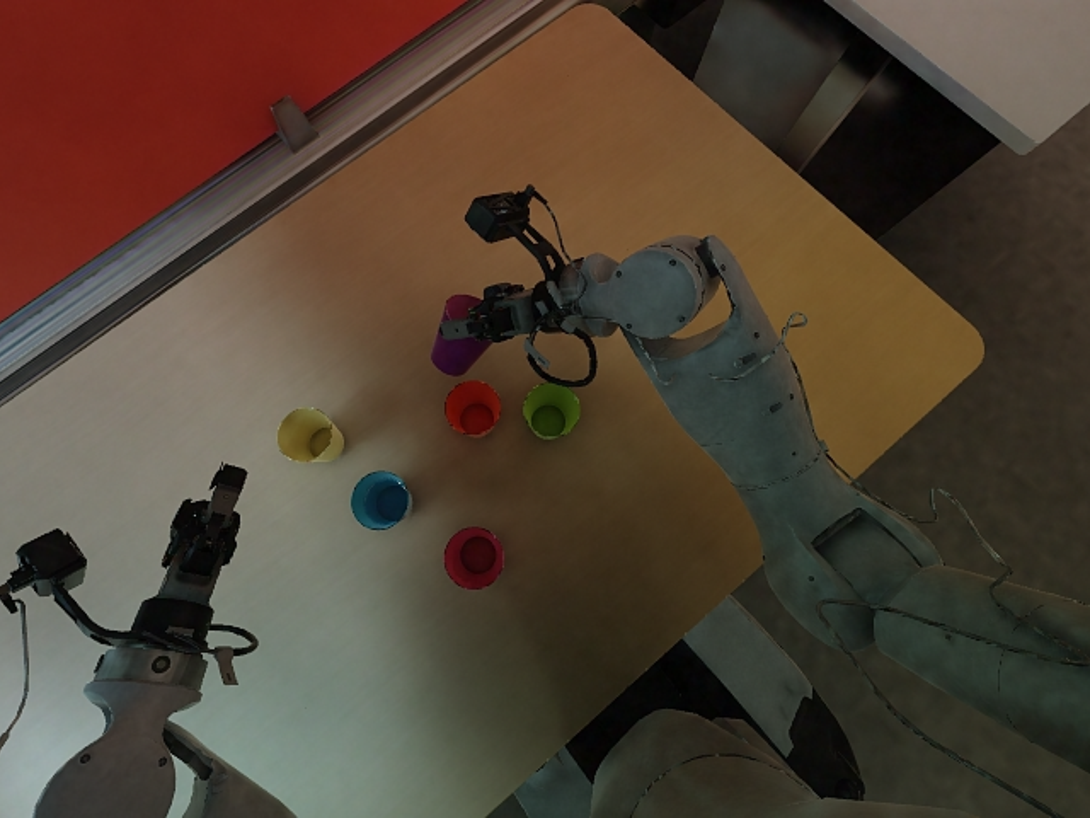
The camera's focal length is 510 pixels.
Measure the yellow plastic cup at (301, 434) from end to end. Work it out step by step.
Physical size ≈ 8.2 cm
Opposite edges: (277, 434), (340, 434)
Apparent size = 340 - 277 = 63 px
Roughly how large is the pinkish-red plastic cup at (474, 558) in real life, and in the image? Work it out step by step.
Physical size ≈ 7.6 cm
Opposite edges: (474, 527), (474, 589)
Apparent size = 589 - 527 = 62 px
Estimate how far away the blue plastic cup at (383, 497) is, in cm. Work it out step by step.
Physical size ≈ 7.7 cm
Opposite edges: (359, 522), (401, 479)
Apparent size = √((401 - 359)² + (522 - 479)²) = 60 px
Depth = focal length × physical size / apparent size = 510 × 7.7 / 60 = 65.5 cm
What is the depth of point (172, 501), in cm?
74.2
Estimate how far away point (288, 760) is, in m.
0.658
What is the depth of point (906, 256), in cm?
155.0
